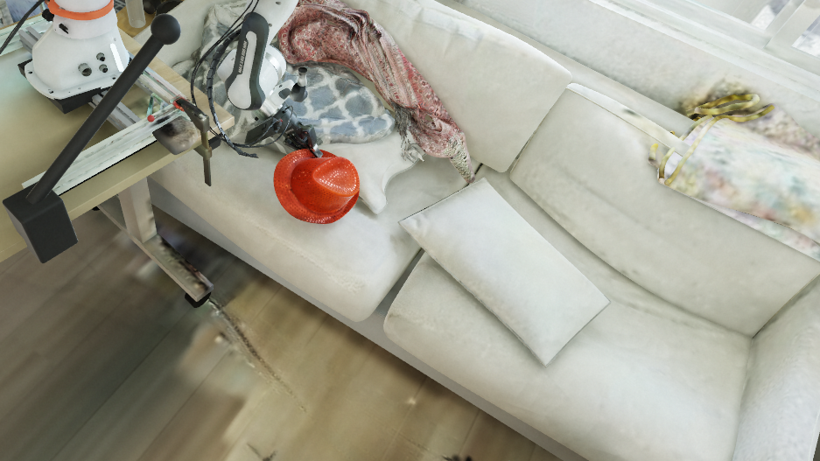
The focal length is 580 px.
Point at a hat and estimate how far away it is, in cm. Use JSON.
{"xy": [304, 186], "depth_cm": 147.4}
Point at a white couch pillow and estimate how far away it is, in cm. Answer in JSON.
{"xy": [466, 224], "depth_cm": 161.0}
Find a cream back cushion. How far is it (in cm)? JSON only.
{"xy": [494, 112], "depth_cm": 172.1}
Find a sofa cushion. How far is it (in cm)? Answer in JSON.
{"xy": [704, 246], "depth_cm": 159.8}
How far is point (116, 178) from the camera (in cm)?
119.6
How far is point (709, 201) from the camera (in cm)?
154.9
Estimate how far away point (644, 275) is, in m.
1.697
